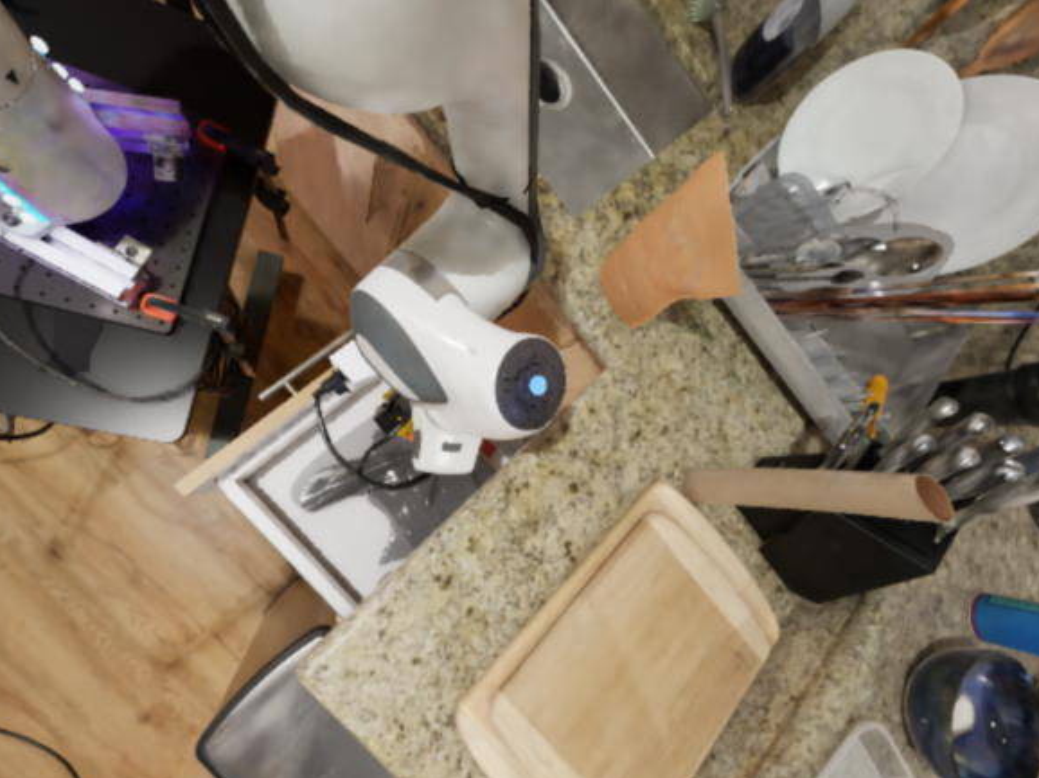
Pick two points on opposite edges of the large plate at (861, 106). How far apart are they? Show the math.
Real span ≈ 16.0 cm
Opposite edges: (856, 59), (879, 177)
Span in the image = √((879 - 856)² + (177 - 59)²) = 120 px
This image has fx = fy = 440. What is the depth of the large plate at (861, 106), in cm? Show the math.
Distance = focal length × real span / span in the image = 440 × 16.0 / 120 = 58.7 cm
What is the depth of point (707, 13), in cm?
72.0
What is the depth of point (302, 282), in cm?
134.3
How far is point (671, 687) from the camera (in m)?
0.576
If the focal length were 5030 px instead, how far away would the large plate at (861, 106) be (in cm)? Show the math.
Distance = focal length × real span / span in the image = 5030 × 16.0 / 120 = 670.7 cm
